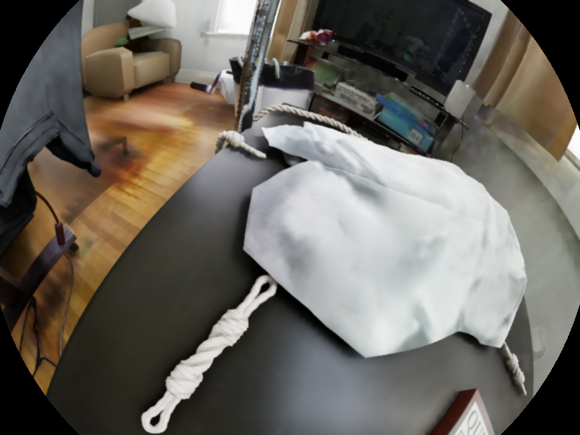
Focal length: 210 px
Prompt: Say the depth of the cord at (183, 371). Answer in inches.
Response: 2.9

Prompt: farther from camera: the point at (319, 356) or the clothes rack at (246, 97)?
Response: clothes rack at (246, 97)

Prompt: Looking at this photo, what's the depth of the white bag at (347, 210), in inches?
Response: 5.6

